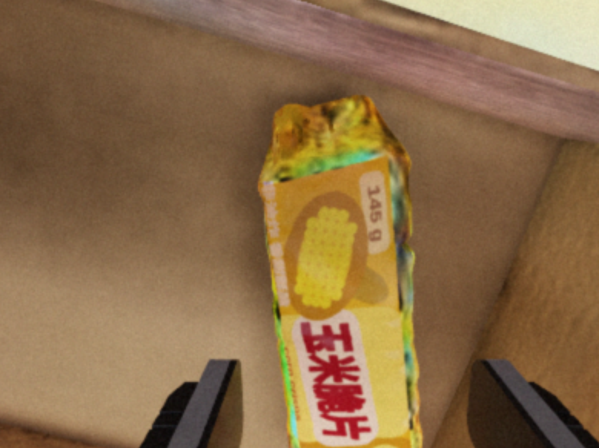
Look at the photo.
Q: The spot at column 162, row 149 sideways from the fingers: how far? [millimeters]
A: Looks like 84 mm to the left.
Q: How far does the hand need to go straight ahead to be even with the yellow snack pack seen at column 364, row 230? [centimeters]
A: Something like 6.7 cm.
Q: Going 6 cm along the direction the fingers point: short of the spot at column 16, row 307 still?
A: yes
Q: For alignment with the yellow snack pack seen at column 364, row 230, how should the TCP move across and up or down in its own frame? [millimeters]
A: You'd move 9 mm to the right and 25 mm up.
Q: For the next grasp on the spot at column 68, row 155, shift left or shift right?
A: Left!
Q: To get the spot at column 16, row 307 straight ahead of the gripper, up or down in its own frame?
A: In gripper coordinates, the vertical direction toward the spot at column 16, row 307 is down.
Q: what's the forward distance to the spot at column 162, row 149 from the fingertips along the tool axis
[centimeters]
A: About 11.7 cm.
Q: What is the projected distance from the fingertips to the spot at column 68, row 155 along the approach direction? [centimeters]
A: That'd be 11.8 cm.
